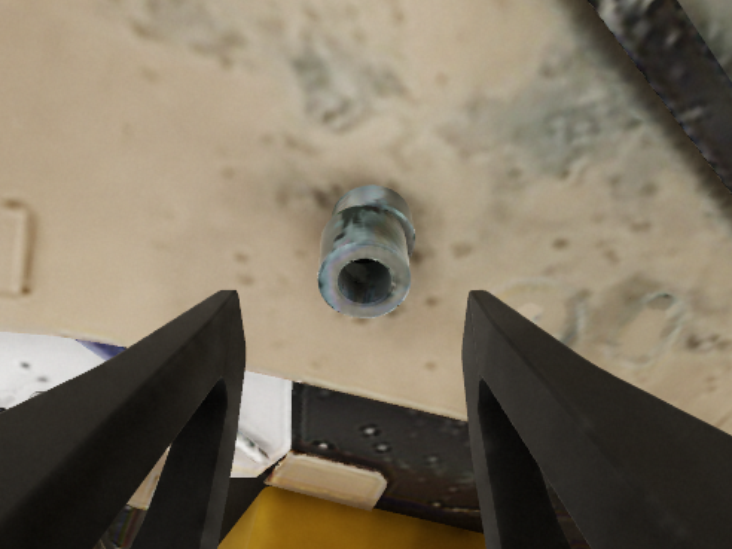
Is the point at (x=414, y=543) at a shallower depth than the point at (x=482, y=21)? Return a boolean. False
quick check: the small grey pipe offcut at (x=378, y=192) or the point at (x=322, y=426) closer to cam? The small grey pipe offcut at (x=378, y=192)
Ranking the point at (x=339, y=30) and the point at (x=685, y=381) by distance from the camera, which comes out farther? The point at (x=685, y=381)
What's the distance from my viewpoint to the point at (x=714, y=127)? Approximately 12.4cm
